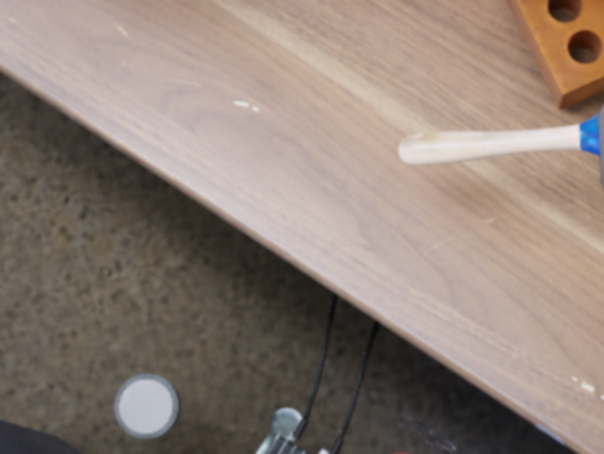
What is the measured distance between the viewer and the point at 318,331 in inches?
76.93

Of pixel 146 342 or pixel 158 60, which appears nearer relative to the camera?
pixel 158 60

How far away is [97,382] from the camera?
1966 mm

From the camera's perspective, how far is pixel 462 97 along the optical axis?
109.3cm

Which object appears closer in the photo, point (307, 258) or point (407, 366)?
point (307, 258)

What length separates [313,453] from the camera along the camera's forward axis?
1.930m

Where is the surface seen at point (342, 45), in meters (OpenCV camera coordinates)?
(0.025, -0.114, 1.106)

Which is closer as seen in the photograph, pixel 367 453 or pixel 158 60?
pixel 158 60

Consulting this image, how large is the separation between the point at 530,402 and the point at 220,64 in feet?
0.942

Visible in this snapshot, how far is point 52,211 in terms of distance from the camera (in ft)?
6.584

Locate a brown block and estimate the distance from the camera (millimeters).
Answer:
(558, 38), 1055 millimeters

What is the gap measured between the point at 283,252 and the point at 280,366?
877mm

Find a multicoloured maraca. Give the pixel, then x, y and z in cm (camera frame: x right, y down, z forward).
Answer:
[441,147], at (7.7, -4.4, 97.0)

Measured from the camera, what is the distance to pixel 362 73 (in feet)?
3.613

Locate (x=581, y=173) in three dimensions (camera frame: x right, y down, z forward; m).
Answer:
(0.172, -0.033, 1.077)

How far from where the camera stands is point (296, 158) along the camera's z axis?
1.095 metres

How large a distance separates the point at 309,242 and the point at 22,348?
959mm

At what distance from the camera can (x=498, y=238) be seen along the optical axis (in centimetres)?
107.5

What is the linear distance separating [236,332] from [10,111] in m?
0.370
